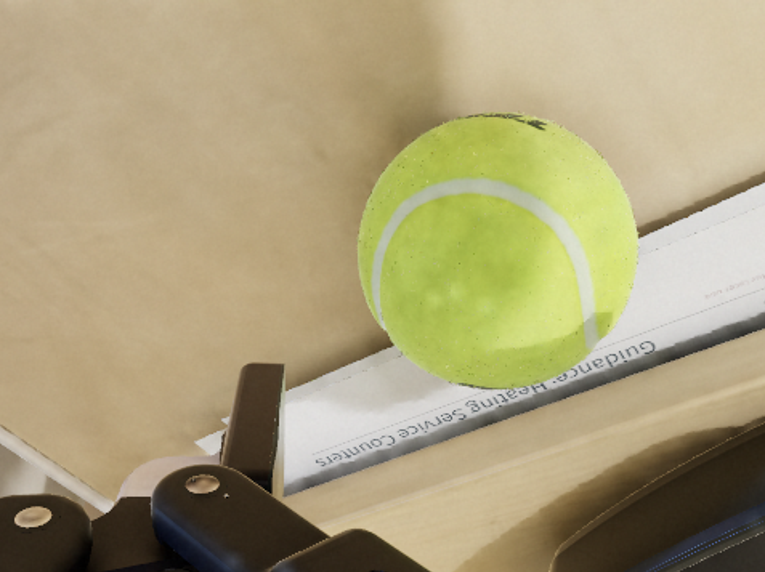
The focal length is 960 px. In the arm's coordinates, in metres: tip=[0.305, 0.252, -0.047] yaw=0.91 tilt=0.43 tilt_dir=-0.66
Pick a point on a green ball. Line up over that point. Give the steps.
Green ball: pixel (493, 273)
Going straight down, the gripper lands at: (508, 218)
Gap right in the picture ≈ -0.002 m
Gap up in the picture ≈ -0.008 m
Picture right, in the arm's axes = (cos(yaw), sin(yaw)) = (cos(0.91), sin(0.91)) = (0.614, 0.790)
Picture up, in the arm's axes = (-sin(yaw), cos(yaw)) = (-0.790, 0.614)
Move = gap right × picture right + gap up × picture up = -0.002 × (0.614, 0.790) + (-0.008) × (-0.790, 0.614) = (0.005, -0.006) m
Target = tip + move = (0.305, 0.252) + (0.005, -0.006) = (0.310, 0.246) m
Length of the move = √(0.005² + (-0.006)²) = 0.008 m
Already lined up (within 0.02 m)? 0.008 < 0.02, so yes
